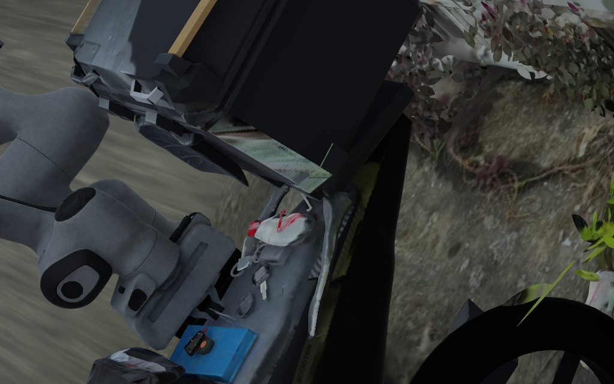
the key at (258, 275) depth estimate	343 centimeters
depth reading for the dark grey oval disc at (245, 304)	343 centimeters
camera-to-keyring at (243, 262) distance	350 centimeters
dist the dark grey oval disc at (245, 304) to the white bottle at (293, 232)	14 centimeters
the spot at (192, 138) distance to camera	322 centimeters
